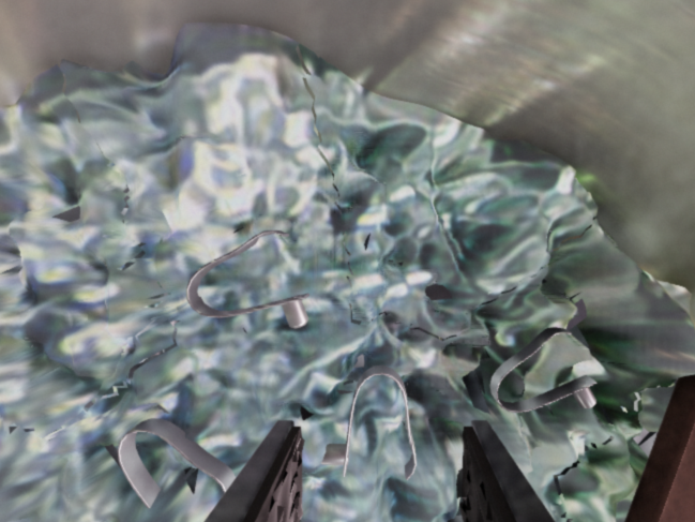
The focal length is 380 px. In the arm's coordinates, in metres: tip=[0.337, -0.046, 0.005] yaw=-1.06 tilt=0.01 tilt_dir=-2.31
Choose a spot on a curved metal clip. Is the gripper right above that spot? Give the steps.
Curved metal clip: pixel (341, 458)
Where the gripper would land: (383, 397)
Gap right in the picture ≈ -0.013 m
Gap up in the picture ≈ -0.011 m
Picture right, in the arm's axes = (cos(yaw), sin(yaw)) = (cos(-1.06), sin(-1.06)) = (0.489, -0.872)
Picture up, in the arm's axes = (-sin(yaw), cos(yaw)) = (0.872, 0.489)
Move = gap right × picture right + gap up × picture up = -0.013 × (0.489, -0.872) + (-0.011) × (0.872, 0.489) = (-0.016, 0.006) m
Target = tip + move = (0.337, -0.046) + (-0.016, 0.006) = (0.321, -0.040) m
Distance to move = √((-0.016)² + 0.006²) = 0.017 m
Lined up (within 0.02 m)? 0.017 < 0.02, so yes
